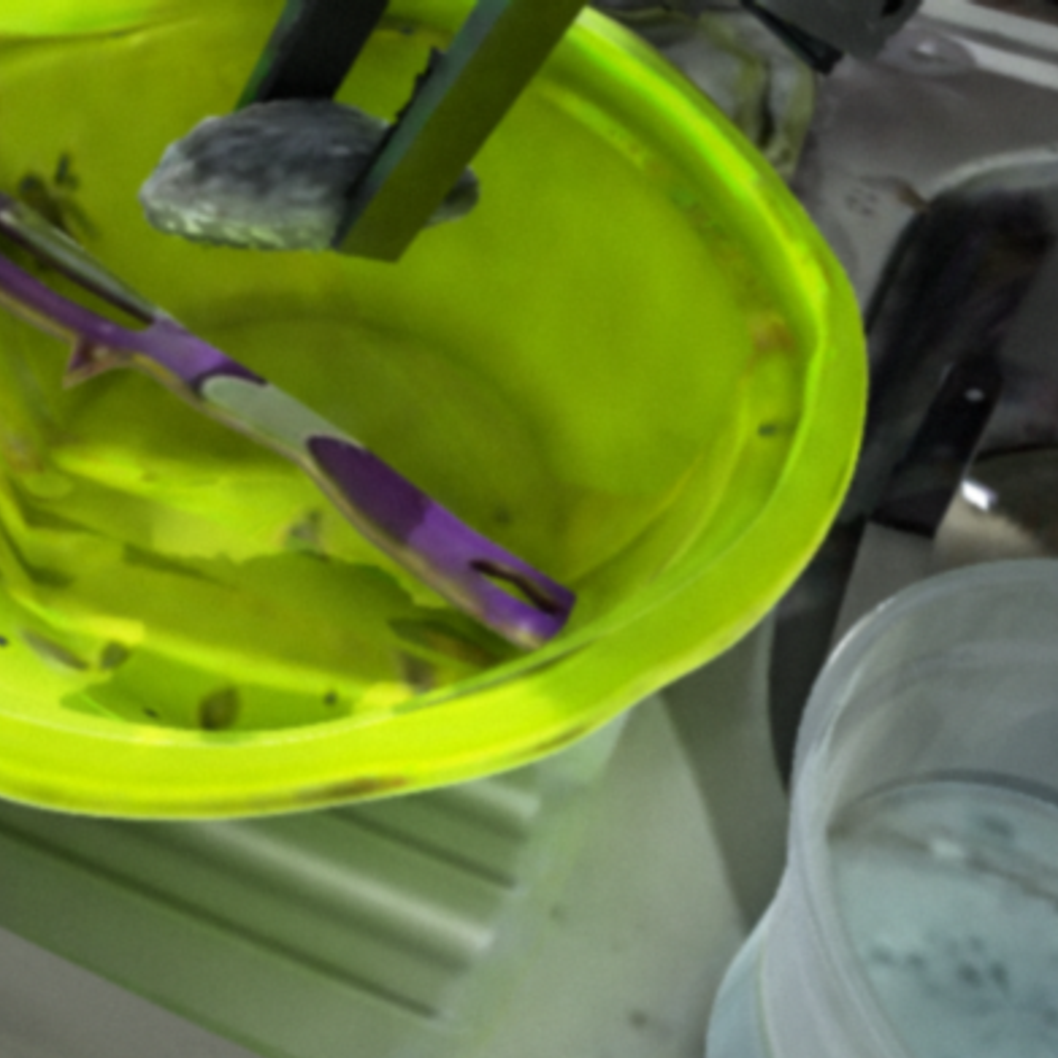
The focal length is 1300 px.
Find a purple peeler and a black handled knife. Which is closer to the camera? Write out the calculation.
Purple peeler: pixel (426, 542), depth ~ 31.2 cm
Black handled knife: pixel (872, 577), depth ~ 47.8 cm
Compare the depths: 31.2 < 47.8
Answer: purple peeler
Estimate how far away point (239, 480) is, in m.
0.346
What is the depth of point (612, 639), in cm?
21.4
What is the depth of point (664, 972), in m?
0.280
